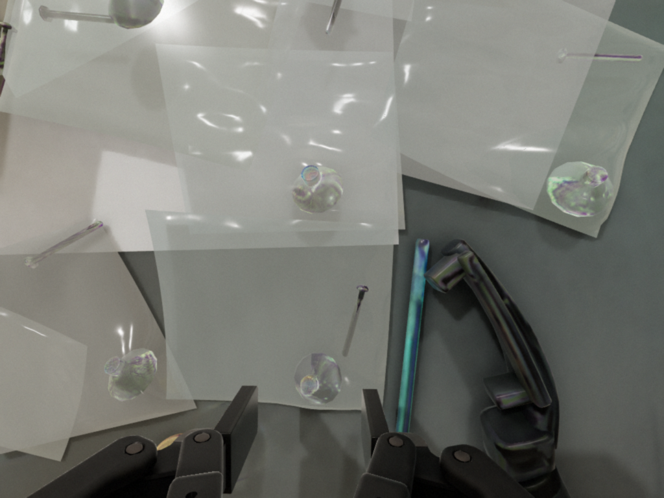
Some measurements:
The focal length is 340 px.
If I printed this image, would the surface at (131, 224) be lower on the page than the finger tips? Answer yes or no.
no
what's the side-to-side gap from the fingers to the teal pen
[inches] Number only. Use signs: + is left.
-2.1
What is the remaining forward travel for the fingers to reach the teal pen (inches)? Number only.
1.2
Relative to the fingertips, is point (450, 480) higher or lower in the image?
lower
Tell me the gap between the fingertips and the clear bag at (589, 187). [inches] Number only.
6.6
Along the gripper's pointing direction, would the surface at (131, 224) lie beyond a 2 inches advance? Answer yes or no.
no
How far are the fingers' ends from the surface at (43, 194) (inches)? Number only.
7.3
